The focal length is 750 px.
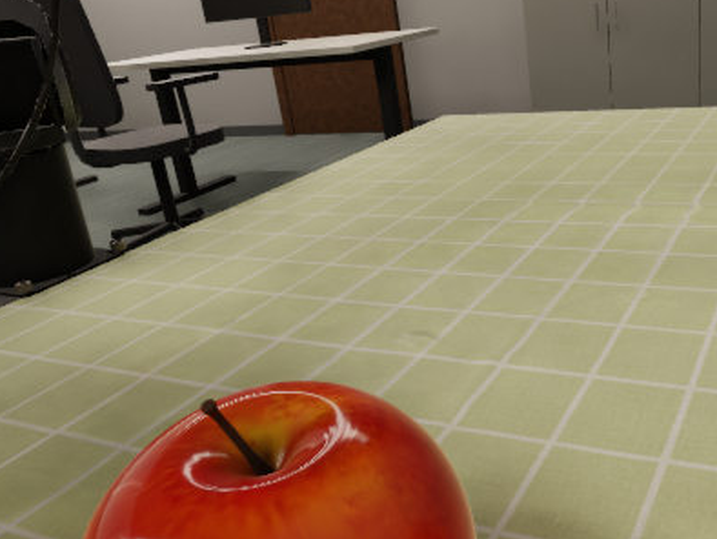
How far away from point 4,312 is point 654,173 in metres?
0.448

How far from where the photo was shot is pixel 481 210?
20.86 inches

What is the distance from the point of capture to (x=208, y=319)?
1.376ft

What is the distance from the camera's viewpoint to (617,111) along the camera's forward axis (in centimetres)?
80.8

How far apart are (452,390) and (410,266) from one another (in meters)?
0.153

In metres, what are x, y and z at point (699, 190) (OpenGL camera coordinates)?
(0.239, 0.056, -0.494)

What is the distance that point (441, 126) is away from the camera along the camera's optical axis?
0.874 metres

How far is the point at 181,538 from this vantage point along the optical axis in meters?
0.134

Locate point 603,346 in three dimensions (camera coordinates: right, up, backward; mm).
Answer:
(106, -33, -311)

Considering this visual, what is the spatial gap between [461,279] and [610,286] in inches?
3.30

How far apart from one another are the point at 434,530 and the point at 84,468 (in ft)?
0.641

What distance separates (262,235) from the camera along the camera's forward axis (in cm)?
55.5

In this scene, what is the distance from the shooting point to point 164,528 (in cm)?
13.7

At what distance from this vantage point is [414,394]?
303 millimetres

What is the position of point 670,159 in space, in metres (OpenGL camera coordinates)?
(0.257, 0.091, -0.583)

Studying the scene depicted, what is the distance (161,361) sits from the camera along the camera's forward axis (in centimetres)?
37.9
